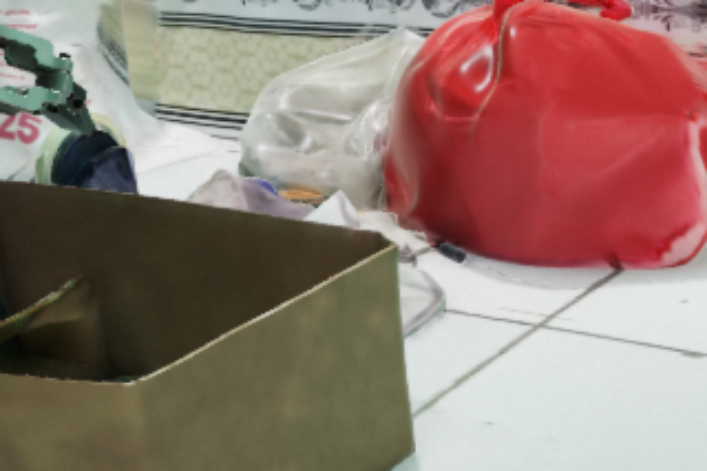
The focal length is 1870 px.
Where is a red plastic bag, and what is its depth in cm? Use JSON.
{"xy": [566, 166], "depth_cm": 142.0}
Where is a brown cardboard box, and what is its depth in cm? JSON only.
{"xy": [261, 301], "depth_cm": 119.6}
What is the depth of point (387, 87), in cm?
172.1
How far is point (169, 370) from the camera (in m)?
0.951
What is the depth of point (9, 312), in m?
1.342
